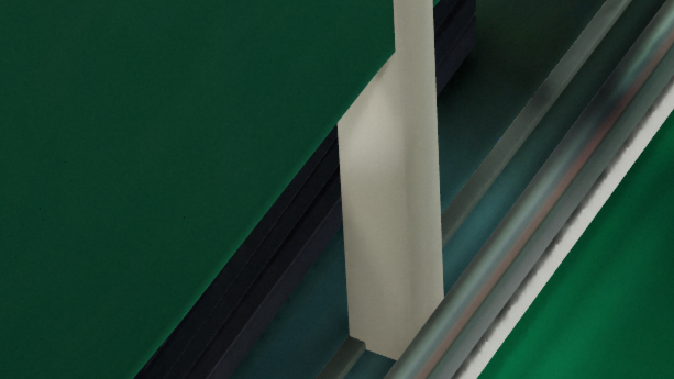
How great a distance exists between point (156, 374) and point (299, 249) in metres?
0.173

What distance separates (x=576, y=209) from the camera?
103.00 inches

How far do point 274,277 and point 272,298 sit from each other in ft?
0.046

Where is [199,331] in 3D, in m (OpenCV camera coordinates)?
(-0.073, 0.076, 2.429)

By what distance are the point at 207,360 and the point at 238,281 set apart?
4.6 centimetres

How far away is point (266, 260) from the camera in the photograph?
2.488 meters

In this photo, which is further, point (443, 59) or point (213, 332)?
point (443, 59)

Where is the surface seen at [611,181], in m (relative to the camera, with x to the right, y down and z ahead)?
(0.159, -0.004, 2.631)

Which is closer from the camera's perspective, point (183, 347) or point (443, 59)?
point (183, 347)

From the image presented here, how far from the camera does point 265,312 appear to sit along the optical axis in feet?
8.241

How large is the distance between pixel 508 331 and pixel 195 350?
0.679ft

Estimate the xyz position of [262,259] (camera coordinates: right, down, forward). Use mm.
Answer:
(-41, 38, 2481)

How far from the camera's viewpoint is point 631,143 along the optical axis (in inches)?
104.48

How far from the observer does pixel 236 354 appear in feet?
8.180

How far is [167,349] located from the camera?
2.387m

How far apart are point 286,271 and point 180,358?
0.127m

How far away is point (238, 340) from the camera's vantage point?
8.160ft

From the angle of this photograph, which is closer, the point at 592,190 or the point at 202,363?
the point at 202,363

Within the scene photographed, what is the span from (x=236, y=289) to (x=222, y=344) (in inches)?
1.25

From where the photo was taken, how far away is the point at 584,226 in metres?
2.605

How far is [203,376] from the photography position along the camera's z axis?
96.77 inches
